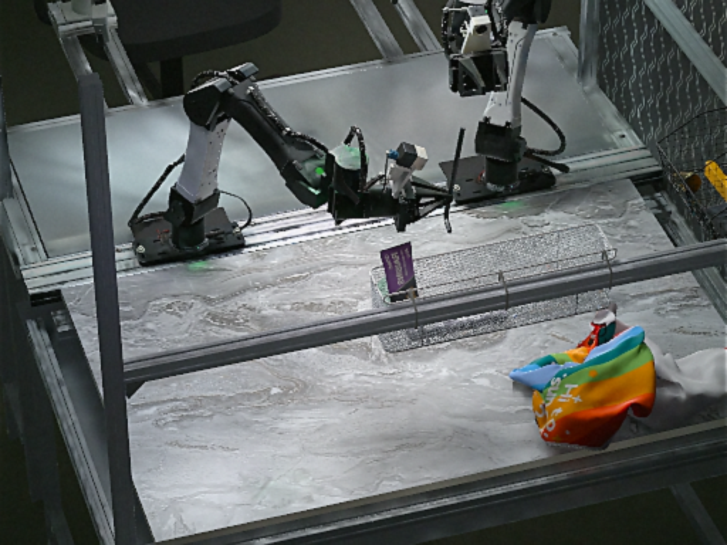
Question: Kindly provide the distance between the snack wrapper at <402, 273> and the colourful striped cloth at <598, 399>.
Answer: Estimated: 45 cm.

Question: Find which of the colourful striped cloth at <598, 399> and the surface at <388, 73> lies farther from the camera.
Answer: I think the surface at <388, 73>.

Question: Guess how far the surface at <74, 129> is from the lens.
Answer: About 545 cm.

Question: Please report the distance between the lens and the snack wrapper at <402, 273>.
Answer: Around 445 cm.

Question: Work out how far the surface at <455, 419> is from the surface at <264, 122>.
Answer: I'd say 60 cm.

Question: Give the depth of the surface at <188, 480> relative to the camera.
Answer: It's 465 cm away.

Question: what is distance of the surface at <455, 419> to the camera
Answer: 477 cm, roughly.

Question: Could you estimate how far the surface at <226, 507> is from the camera?
Answer: Roughly 460 cm.

